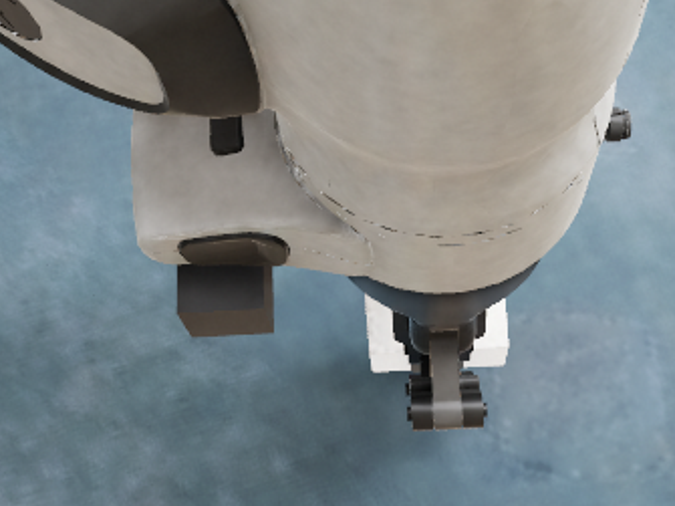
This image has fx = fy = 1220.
Operator: What's the distance to pixel 77,103 from the camera position (mm)?
Robot: 626 mm
Operator: I'm trying to figure out if pixel 295,279 or pixel 182,35 is closer to the camera. Which?
Robot: pixel 182,35
Operator: How far into the scene is pixel 107,257, counting from the camera (mm)?
Robot: 595 mm
Operator: How far away does pixel 299,234 sit from the point where this was shot (mm)?
Robot: 320 mm
Operator: Estimate the distance from the camera to pixel 581,73. Answer in mm.
Robot: 238 mm
Operator: Pixel 609,196 to pixel 299,234, how far (mm)?
Robot: 301 mm
